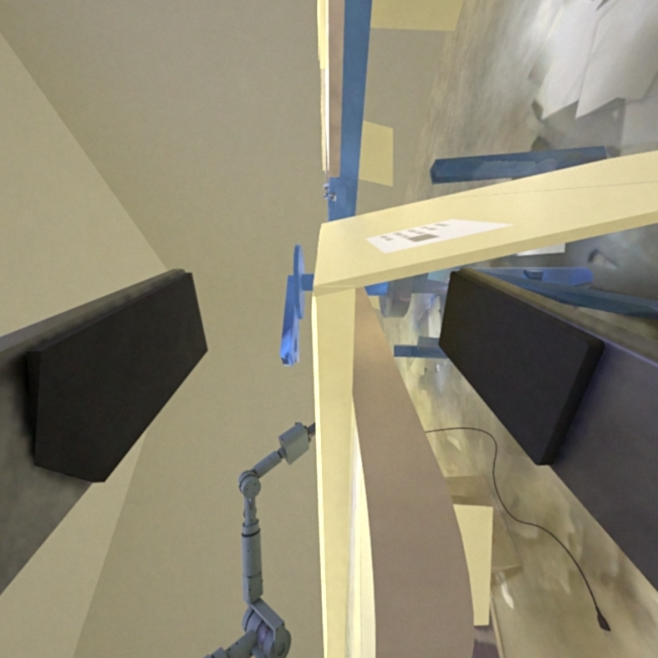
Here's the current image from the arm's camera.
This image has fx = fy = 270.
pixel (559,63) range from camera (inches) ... 39.0
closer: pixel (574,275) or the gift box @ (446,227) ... gift box @ (446,227)
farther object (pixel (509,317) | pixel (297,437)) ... pixel (297,437)
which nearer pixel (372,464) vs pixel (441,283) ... pixel (372,464)
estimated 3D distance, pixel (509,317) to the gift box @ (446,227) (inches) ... 2.4
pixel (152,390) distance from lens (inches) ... 2.7
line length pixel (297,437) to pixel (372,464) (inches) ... 34.6
